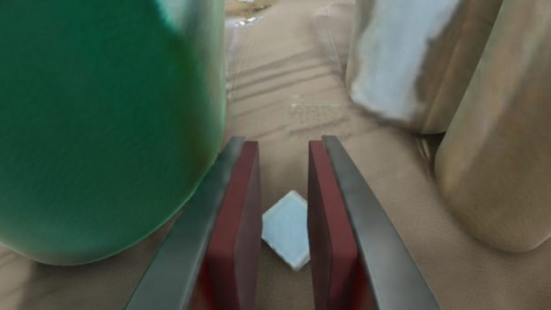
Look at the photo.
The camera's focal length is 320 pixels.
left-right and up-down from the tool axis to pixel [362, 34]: right by 30 millimeters; up by 37 millimeters
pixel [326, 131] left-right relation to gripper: right
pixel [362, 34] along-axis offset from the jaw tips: 57 millimeters
